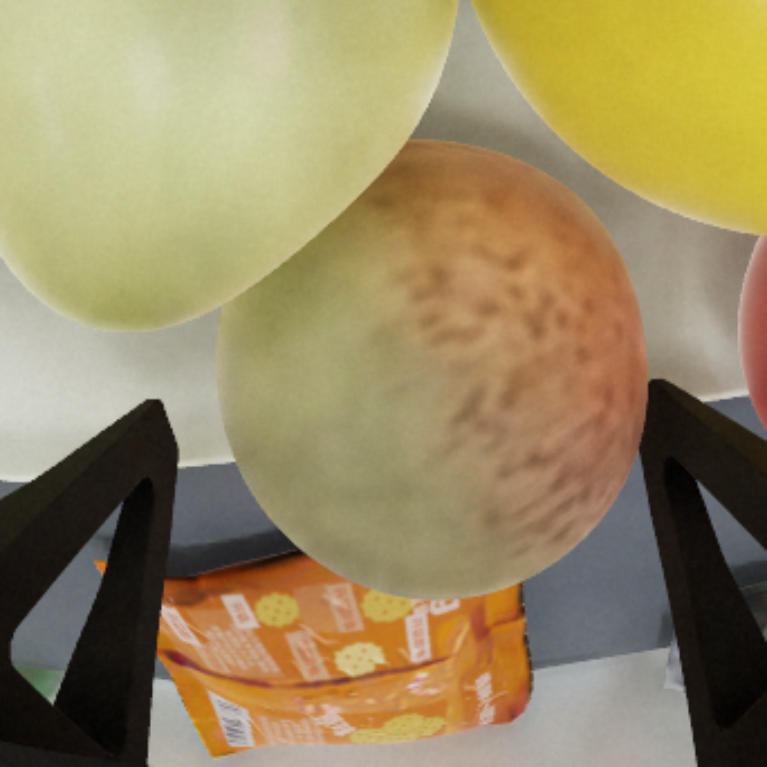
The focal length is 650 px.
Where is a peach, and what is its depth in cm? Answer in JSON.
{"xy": [451, 326], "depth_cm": 8.4}
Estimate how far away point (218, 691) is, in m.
0.24
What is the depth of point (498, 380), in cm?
8.4
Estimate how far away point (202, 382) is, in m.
0.16
